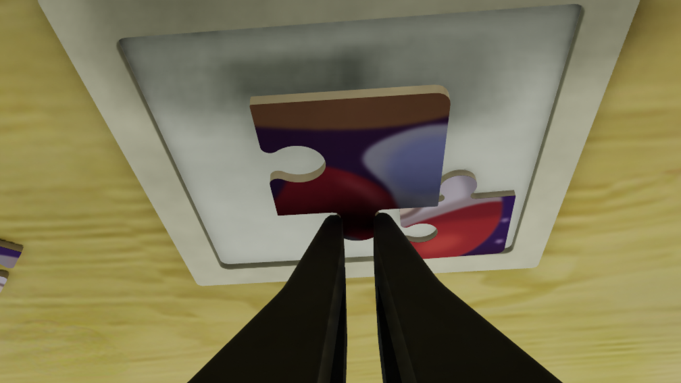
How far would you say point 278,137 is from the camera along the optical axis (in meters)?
0.094

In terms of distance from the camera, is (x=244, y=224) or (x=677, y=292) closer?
(x=244, y=224)

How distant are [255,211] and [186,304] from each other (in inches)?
2.73

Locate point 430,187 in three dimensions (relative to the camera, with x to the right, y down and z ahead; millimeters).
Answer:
(17, -1, 105)

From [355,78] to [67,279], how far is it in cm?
13.0

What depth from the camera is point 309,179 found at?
10.3cm

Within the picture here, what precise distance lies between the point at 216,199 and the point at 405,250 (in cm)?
7.5

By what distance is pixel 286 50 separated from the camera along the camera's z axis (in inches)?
4.57

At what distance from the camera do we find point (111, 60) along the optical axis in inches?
4.52

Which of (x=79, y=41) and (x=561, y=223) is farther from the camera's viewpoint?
(x=561, y=223)

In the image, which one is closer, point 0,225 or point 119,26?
point 119,26

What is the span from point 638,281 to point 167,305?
0.169 meters

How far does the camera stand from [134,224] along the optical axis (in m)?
0.168

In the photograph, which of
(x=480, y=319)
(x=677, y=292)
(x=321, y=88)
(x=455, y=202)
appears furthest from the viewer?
(x=677, y=292)

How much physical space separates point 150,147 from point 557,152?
9.8 cm

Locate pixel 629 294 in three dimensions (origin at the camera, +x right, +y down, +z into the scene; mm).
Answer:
(106, 38, 209)

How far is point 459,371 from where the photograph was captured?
0.062m

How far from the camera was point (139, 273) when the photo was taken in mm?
191

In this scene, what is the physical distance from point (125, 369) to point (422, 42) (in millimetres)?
213

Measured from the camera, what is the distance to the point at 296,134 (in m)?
0.093

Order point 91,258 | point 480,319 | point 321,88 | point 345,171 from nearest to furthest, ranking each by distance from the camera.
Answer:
point 480,319 → point 345,171 → point 321,88 → point 91,258

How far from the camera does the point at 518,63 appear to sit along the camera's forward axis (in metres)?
0.120

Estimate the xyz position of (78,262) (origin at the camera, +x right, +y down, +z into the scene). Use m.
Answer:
(-0.084, 0.023, 0.184)
